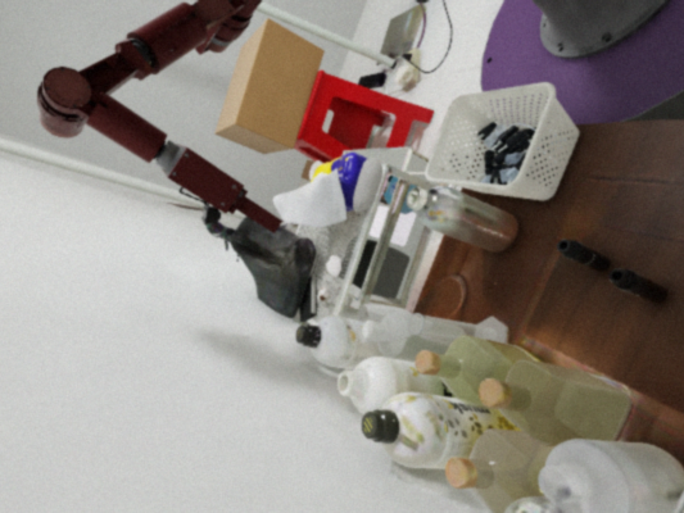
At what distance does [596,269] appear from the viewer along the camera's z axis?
539mm

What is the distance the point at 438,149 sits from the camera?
0.724 meters

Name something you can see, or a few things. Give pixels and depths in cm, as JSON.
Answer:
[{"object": "corked bottle", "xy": [546, 398], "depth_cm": 42.9}, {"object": "white plastic basket", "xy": [466, 108], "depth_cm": 71.8}, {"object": "black bottle", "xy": [653, 295], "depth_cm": 47.0}, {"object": "red plastic stool", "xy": [359, 107], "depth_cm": 180.3}]

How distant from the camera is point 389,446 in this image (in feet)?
1.562

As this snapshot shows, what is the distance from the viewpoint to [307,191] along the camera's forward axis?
0.779 m

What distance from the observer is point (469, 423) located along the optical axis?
50.0cm

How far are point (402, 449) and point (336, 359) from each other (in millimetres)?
217

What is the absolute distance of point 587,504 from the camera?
1.177 feet

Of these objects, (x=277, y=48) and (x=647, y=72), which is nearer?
(x=647, y=72)

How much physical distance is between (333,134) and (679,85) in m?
1.290

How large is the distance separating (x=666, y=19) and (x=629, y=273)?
0.485 meters

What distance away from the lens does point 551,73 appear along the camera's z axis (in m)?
0.816

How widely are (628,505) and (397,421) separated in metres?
0.212

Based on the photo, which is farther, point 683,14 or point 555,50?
point 555,50

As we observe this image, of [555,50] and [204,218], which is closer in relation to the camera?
[204,218]

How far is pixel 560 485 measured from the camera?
0.351 metres

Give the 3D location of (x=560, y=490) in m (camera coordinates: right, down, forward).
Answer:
(0.182, 0.196, 0.350)

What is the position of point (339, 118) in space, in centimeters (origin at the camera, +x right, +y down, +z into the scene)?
(-1.3, -59.6, 176.1)
